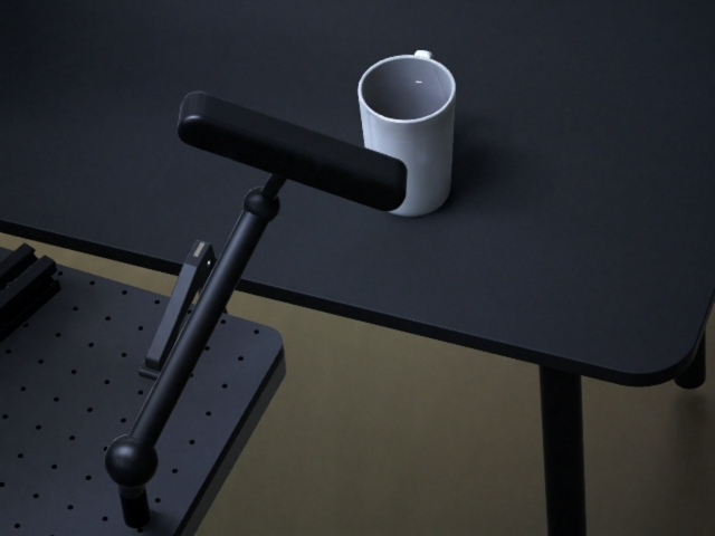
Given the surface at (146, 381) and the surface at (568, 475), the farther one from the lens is the surface at (568, 475).
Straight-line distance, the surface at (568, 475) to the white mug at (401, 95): 43 cm.
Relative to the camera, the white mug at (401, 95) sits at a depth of 222 cm.
